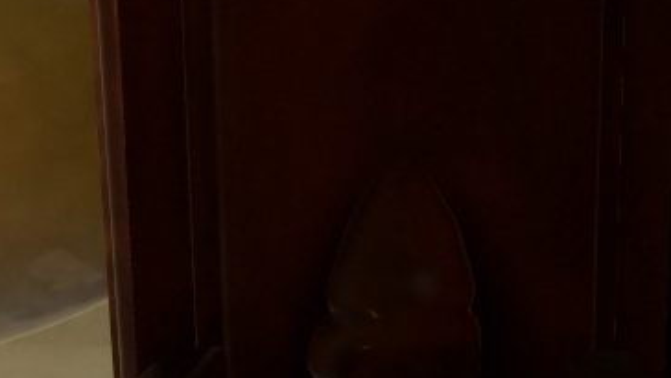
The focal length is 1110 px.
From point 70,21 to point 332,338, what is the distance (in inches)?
16.80

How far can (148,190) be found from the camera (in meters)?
0.141

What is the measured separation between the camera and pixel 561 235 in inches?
5.50

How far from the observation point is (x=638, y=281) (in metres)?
0.147

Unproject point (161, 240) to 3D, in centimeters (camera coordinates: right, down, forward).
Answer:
(-2.2, 0.7, 14.2)

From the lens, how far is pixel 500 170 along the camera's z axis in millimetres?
138

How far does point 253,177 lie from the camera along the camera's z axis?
13.6 centimetres

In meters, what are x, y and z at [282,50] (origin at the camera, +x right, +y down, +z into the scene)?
(-0.006, -0.016, 0.135)

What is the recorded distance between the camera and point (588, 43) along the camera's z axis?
0.450ft

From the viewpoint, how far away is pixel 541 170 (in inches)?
5.46

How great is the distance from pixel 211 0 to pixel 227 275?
33 mm

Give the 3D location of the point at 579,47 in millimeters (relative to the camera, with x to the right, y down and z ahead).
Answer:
(30, -18, 137)

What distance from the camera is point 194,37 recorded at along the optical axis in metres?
0.137

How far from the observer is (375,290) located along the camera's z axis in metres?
0.131
